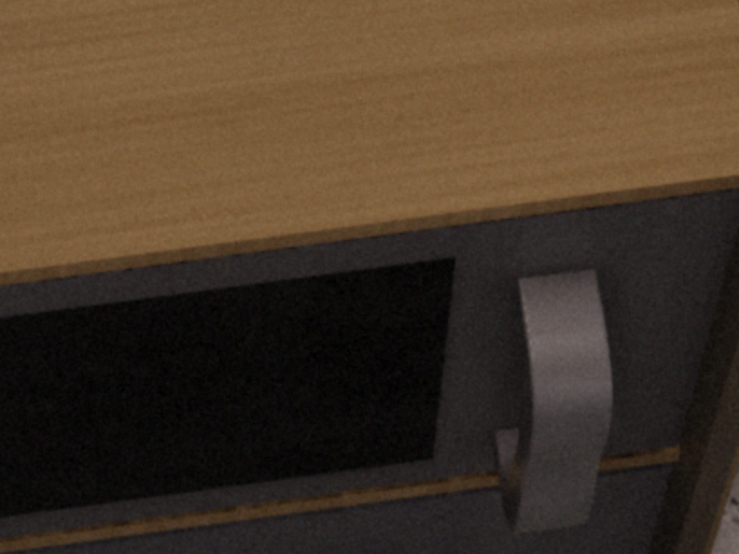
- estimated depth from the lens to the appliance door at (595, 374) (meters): 1.44
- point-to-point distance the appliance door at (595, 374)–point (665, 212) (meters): 0.07
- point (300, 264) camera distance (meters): 1.40
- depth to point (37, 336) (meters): 1.43
